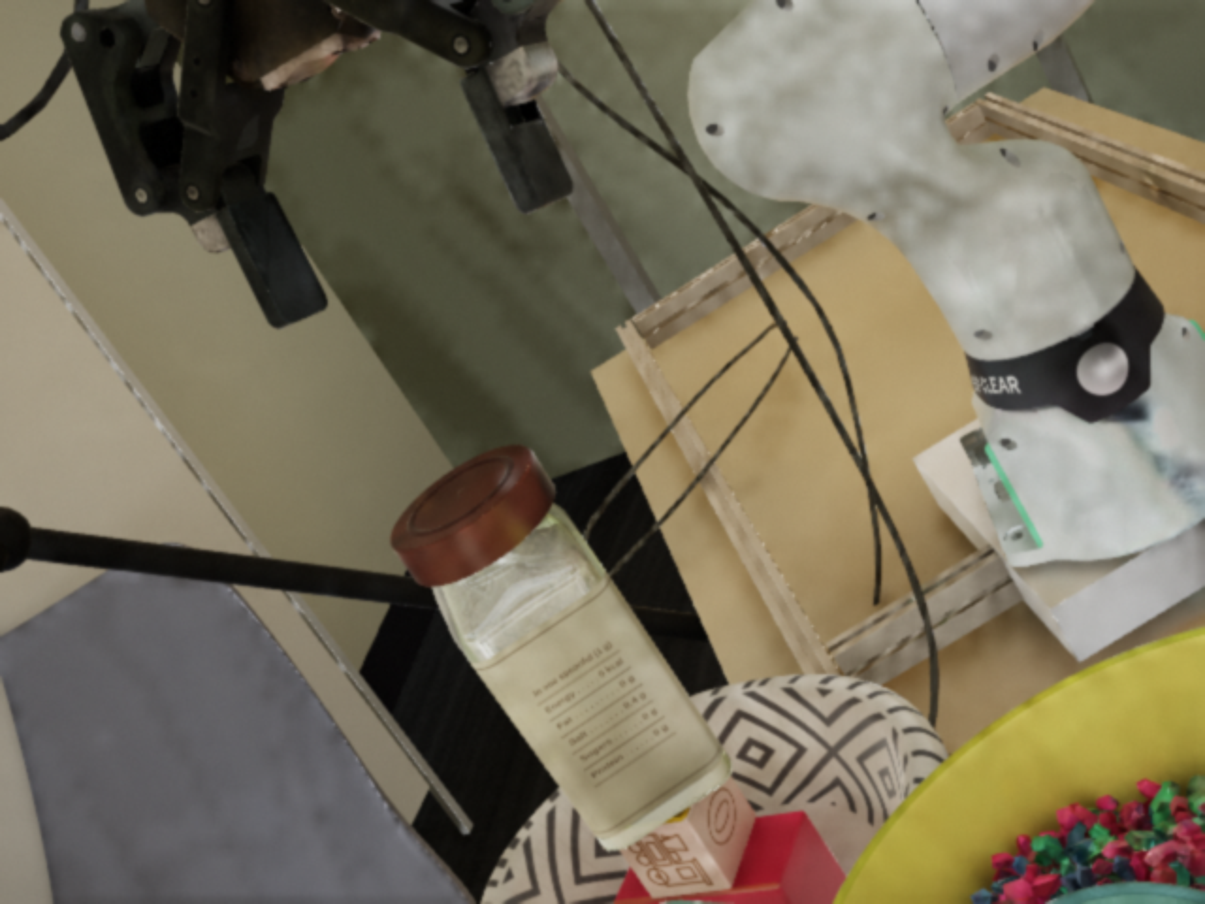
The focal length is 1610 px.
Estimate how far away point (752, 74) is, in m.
0.854
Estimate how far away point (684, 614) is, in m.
1.316
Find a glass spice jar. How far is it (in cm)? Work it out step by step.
Position in the image: (588, 682)
Edges: (515, 726), (649, 637)
Apparent size = √((649 − 515)² + (726 − 637)²) = 161 px
True size ≈ 4.3 cm
Depth = focal length × true size ÷ apparent size = 1610 × 4.3 ÷ 161 = 43.0 cm
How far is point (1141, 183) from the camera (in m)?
1.444
